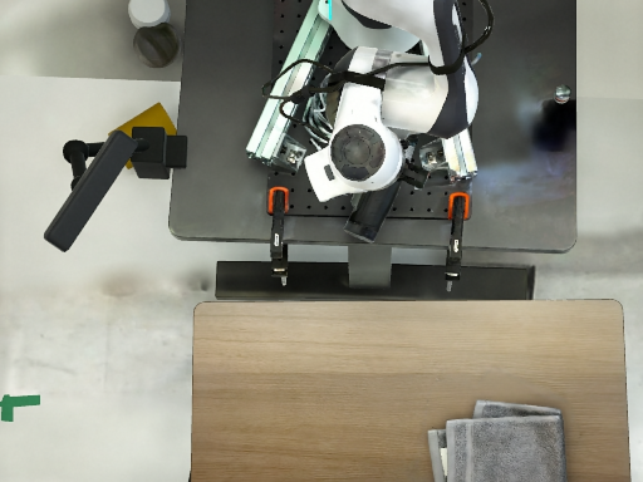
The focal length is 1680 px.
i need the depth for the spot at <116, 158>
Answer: 220 cm
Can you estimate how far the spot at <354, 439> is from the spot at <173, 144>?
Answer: 52 cm
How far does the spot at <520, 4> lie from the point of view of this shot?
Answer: 256 cm
